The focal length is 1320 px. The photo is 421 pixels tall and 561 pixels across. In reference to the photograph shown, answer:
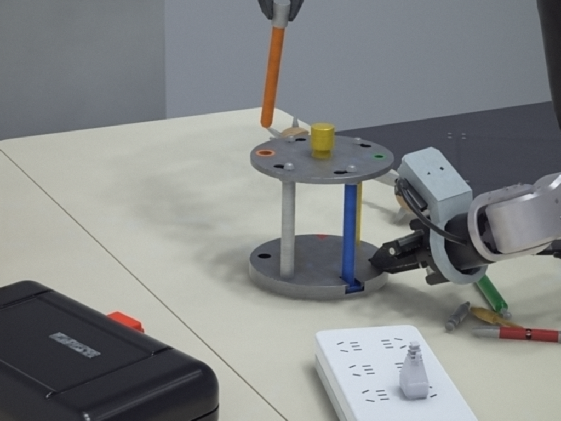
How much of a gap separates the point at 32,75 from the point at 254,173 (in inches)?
14.78

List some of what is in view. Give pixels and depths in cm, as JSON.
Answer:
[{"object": "dark grey peg", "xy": [456, 317], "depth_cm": 115.6}, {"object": "grey round plate", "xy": [328, 151], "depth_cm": 122.2}, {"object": "green rod", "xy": [494, 294], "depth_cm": 119.6}, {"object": "red bar", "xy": [490, 333], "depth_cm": 113.5}, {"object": "blue rod", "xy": [348, 249], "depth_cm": 120.3}]

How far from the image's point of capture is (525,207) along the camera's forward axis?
1.091 metres

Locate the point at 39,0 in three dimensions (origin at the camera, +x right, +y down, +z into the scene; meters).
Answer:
(-0.314, -0.273, 1.714)

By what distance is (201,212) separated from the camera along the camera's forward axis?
56.10 inches

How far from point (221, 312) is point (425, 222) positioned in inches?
8.02

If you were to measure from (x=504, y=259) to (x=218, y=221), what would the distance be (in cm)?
37.5

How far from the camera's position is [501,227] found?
43.39 inches

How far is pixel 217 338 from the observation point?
3.707 feet

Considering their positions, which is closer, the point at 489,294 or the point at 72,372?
the point at 72,372

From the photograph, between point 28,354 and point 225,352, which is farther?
point 225,352

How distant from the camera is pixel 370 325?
3.800ft

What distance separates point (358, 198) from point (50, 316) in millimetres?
375

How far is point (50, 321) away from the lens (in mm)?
1008

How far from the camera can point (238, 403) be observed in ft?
3.348

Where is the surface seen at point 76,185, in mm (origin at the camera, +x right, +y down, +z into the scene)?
(-233, -28, 1505)

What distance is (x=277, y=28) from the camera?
1238mm

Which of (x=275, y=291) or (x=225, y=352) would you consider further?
(x=275, y=291)
